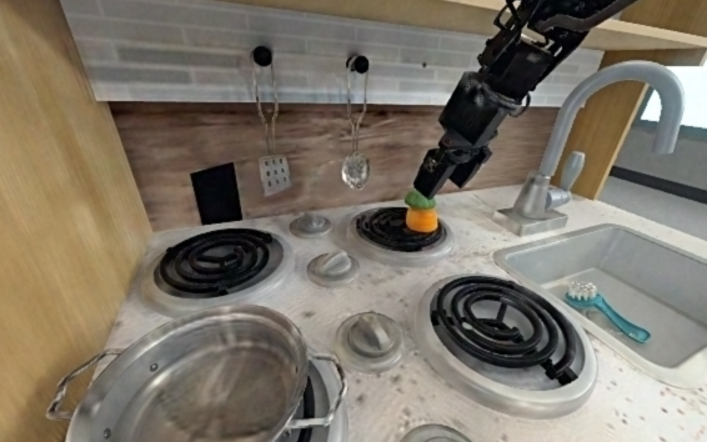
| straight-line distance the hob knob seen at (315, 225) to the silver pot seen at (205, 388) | 21.7 cm. |
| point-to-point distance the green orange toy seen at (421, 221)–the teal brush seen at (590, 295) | 22.9 cm. |
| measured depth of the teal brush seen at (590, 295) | 33.5 cm. |
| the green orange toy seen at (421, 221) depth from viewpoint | 33.1 cm. |
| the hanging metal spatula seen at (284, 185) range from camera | 33.7 cm. |
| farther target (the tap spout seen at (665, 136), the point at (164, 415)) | The tap spout seen at (665, 136). |
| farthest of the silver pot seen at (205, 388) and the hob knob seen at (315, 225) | The hob knob. |
